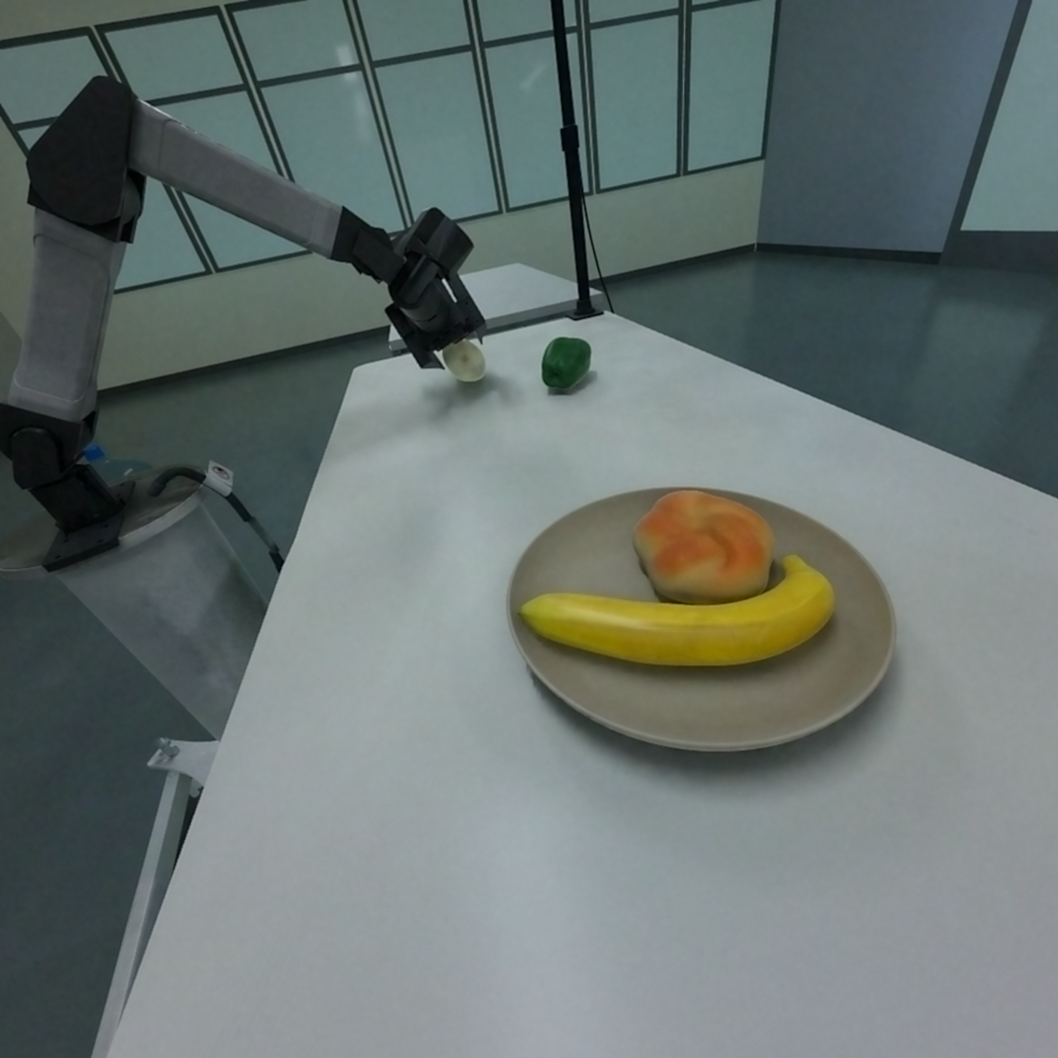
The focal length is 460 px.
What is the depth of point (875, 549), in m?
0.330
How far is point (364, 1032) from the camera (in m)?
0.174
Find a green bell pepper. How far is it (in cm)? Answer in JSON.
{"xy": [563, 374], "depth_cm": 66.2}
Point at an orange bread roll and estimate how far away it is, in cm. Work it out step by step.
Pixel: (679, 545)
Edge pixels: (632, 532), (769, 566)
Span in pixels = √((769 - 632)² + (566 - 532)²) = 141 px
Physical span ≈ 9.0 cm
Depth = focal length · physical span / span in pixels = 460 · 9.0 / 141 = 29.4 cm
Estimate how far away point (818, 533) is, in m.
0.315
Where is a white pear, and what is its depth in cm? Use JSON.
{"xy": [461, 355], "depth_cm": 76.0}
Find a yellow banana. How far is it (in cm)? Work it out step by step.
Pixel: (586, 620)
Edge pixels: (558, 642), (834, 598)
Span in pixels = √((834 - 558)² + (642 - 598)²) = 279 px
Physical span ≈ 15.6 cm
Depth = focal length · physical span / span in pixels = 460 · 15.6 / 279 = 25.7 cm
